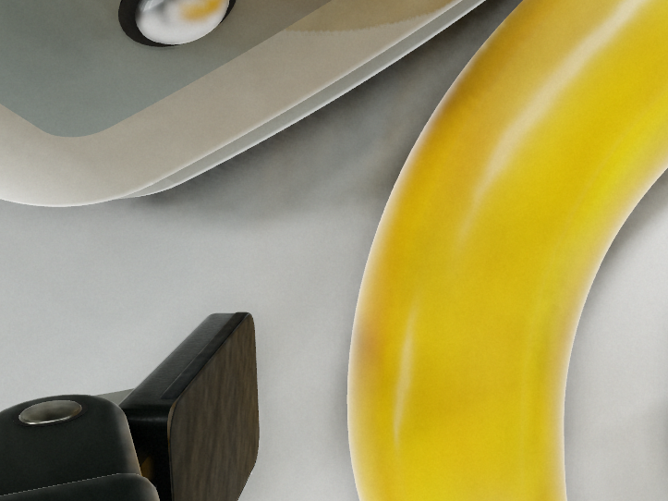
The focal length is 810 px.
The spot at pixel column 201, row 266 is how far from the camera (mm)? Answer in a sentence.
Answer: That's 158 mm.
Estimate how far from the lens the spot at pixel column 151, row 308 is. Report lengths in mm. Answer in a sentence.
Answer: It's roughly 158 mm from the lens.
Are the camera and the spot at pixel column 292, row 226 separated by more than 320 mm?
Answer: No.
